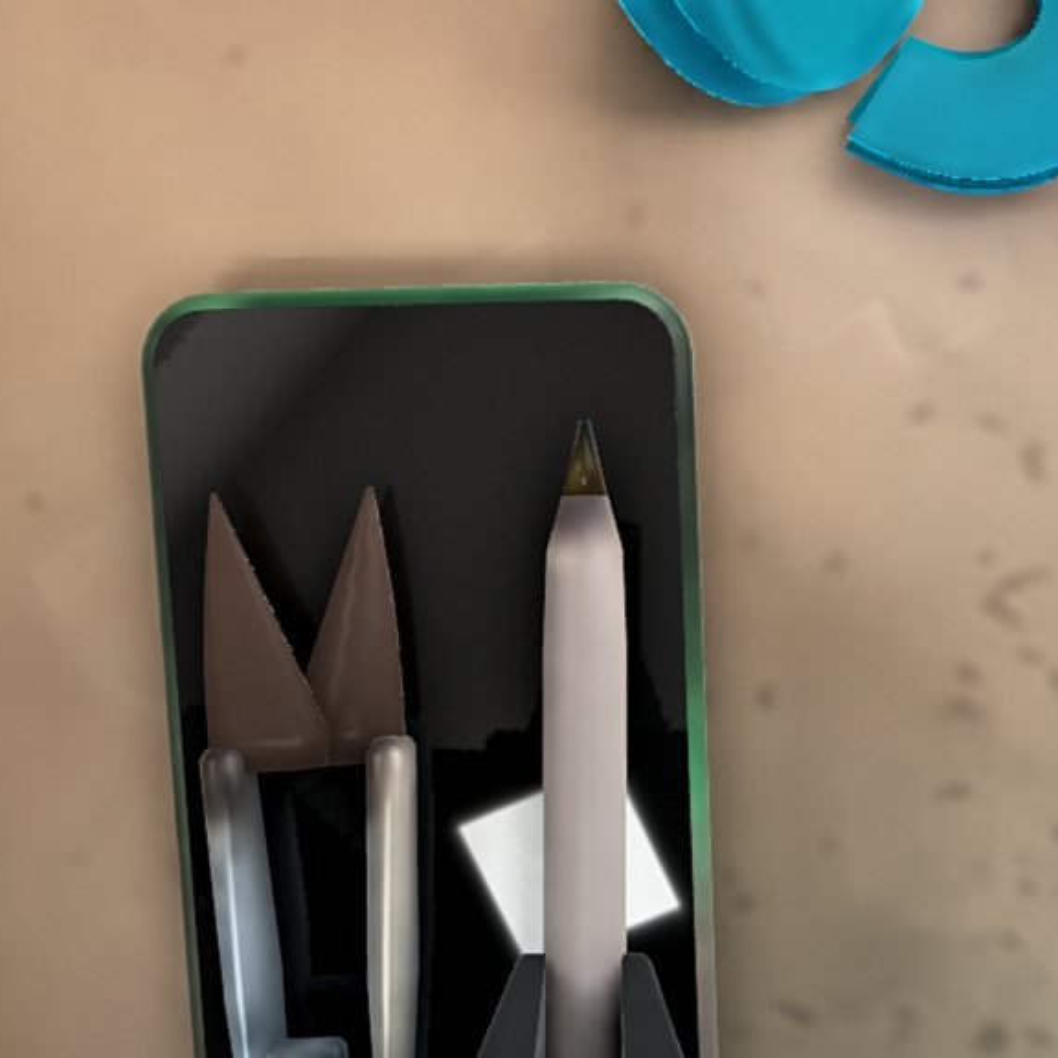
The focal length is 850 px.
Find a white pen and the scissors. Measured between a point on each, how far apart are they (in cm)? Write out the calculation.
White pen: pixel (592, 667), depth ≈ 10.4 cm
Scissors: pixel (340, 704), depth ≈ 11.8 cm
Gap across the image ≈ 3.6 cm
Depth gap = 11.8 - 10.4 = 1.4 cm
Distance = √(gap across the image² + depth gap²) = √(3.6² + 1.4²) = 3.9 cm
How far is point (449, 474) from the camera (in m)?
0.121
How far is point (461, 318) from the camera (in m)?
0.120
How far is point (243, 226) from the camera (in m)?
0.140
